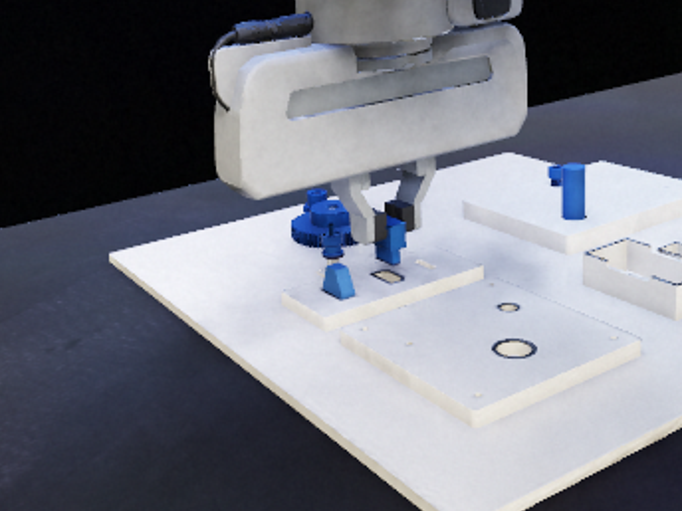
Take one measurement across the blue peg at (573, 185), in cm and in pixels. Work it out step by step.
Actual size: about 3.8 cm
Opposite edges: (573, 164), (573, 219)
Size in pixels = 219 - 164 = 55 px
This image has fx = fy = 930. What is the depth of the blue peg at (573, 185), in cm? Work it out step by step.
Depth = focal length * actual size / size in pixels = 930 * 3.8 / 55 = 64.3 cm
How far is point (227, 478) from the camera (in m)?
0.396
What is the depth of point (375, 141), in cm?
51.8
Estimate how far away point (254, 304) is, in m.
0.558
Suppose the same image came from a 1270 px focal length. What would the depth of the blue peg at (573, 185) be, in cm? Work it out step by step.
Depth = focal length * actual size / size in pixels = 1270 * 3.8 / 55 = 87.7 cm
